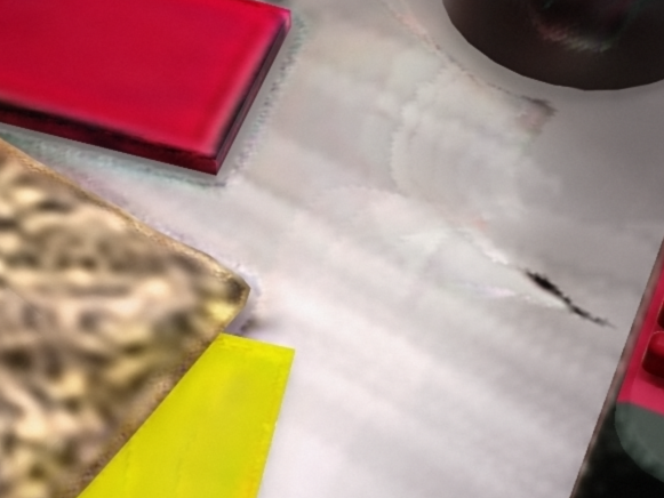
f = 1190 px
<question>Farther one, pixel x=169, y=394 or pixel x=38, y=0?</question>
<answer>pixel x=38, y=0</answer>
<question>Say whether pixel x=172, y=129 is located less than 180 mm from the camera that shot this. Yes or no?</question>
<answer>No.</answer>
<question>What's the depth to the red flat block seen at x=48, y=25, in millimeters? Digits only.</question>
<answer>394</answer>
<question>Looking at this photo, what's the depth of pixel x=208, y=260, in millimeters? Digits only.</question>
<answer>333</answer>
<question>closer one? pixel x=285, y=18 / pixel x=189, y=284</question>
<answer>pixel x=189, y=284</answer>
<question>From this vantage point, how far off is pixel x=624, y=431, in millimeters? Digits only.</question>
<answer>156</answer>
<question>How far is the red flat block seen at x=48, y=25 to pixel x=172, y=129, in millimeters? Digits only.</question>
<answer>66</answer>
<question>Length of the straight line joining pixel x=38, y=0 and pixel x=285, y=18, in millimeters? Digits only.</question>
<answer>85</answer>
